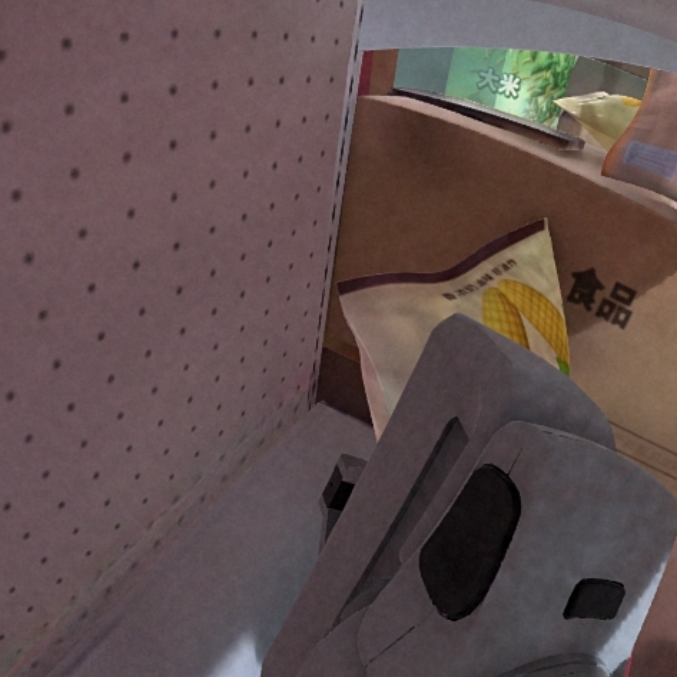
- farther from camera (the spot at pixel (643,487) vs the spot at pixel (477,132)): The spot at pixel (477,132)
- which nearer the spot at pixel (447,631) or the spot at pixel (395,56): The spot at pixel (447,631)
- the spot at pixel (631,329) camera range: 0.276 m
